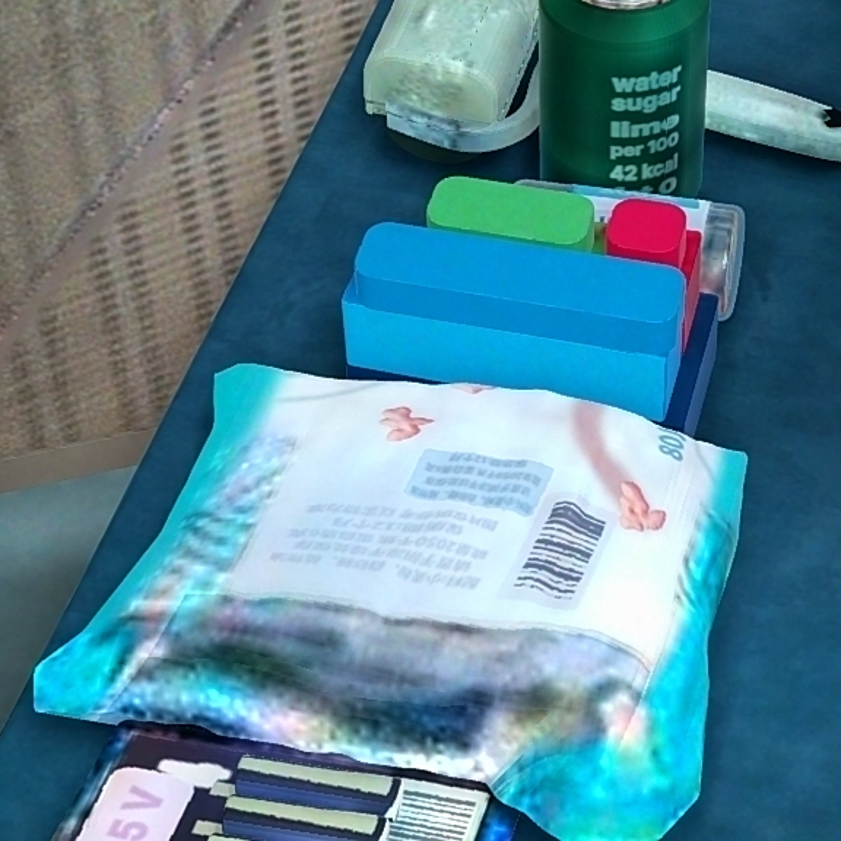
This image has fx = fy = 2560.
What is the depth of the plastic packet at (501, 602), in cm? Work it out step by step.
Physical size ≈ 18.5 cm
Endpoints: (166, 520), (706, 652)
Size in the image = √((706 - 166)² + (652 - 520)²) = 556 px
Depth = focal length × physical size / size in the image = 2560 × 18.5 / 556 = 85.2 cm
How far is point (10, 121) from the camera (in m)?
1.61
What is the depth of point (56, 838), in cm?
79.9
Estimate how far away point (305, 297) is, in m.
0.98
